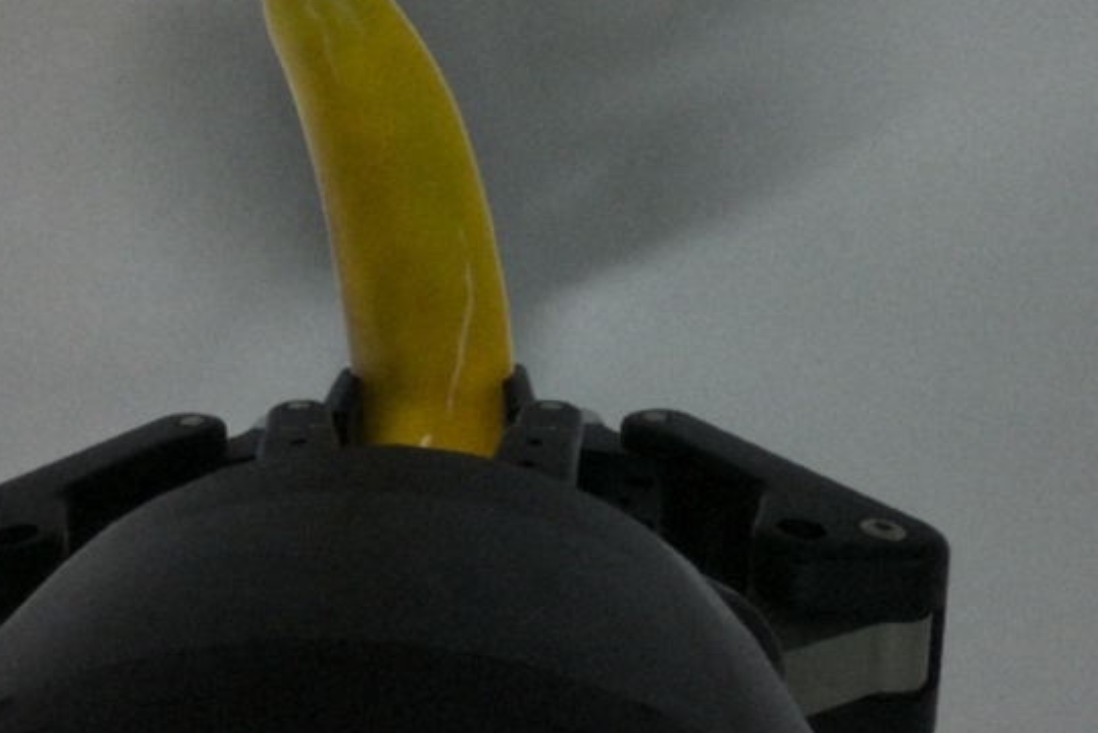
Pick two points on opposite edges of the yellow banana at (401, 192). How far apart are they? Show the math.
True size ~ 3.5 cm
Opposite edges: (324, 210), (479, 174)
Size in pixels = sqrt((479 - 324)**2 + (210 - 174)**2) = 159 px
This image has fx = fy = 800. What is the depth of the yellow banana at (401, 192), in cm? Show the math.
Depth = focal length * true size / size in pixels = 800 * 3.5 / 159 = 17.6 cm
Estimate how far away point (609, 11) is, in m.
0.21
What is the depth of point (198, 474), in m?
0.14
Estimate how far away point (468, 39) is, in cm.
21.6
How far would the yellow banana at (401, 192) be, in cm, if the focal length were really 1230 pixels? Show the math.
Depth = focal length * true size / size in pixels = 1230 * 3.5 / 159 = 27.1 cm
